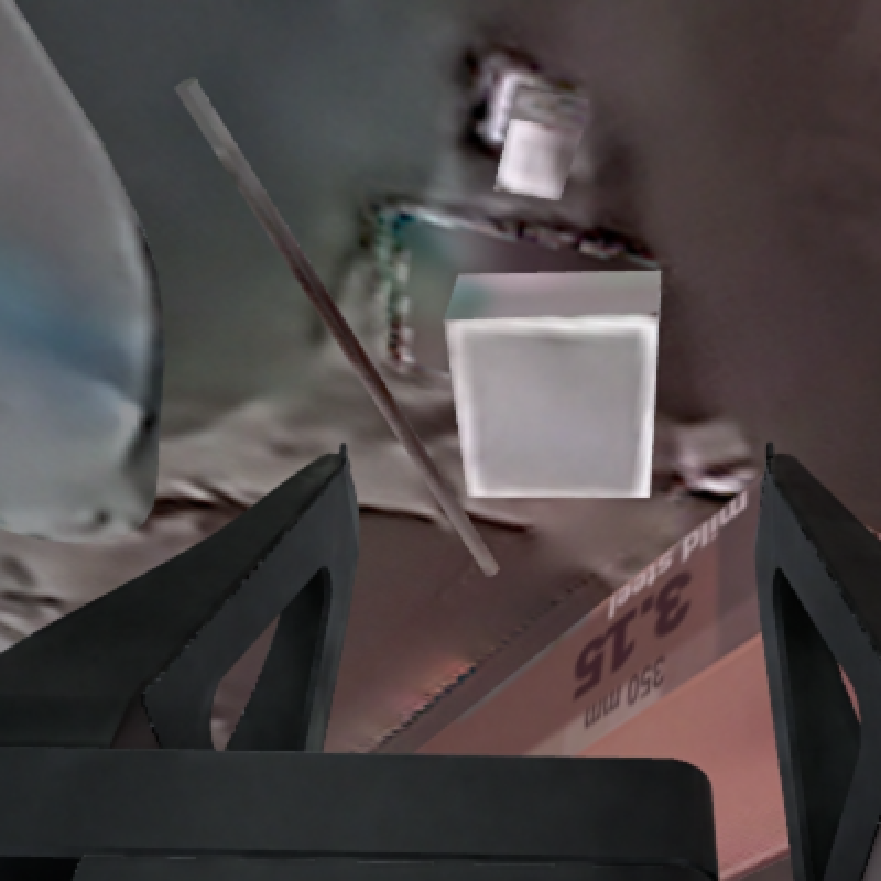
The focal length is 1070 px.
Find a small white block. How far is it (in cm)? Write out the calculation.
Position in the image: (571, 338)
Edge pixels: (451, 384), (655, 384)
Size in pixels = 655 - 451 = 204 px
True size ≈ 3.5 cm
Depth = focal length × true size / size in pixels = 1070 × 3.5 / 204 = 18.4 cm
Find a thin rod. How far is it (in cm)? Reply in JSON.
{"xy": [465, 527], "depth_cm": 22.9}
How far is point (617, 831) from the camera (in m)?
0.080
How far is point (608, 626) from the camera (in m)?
0.238
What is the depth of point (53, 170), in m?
0.173
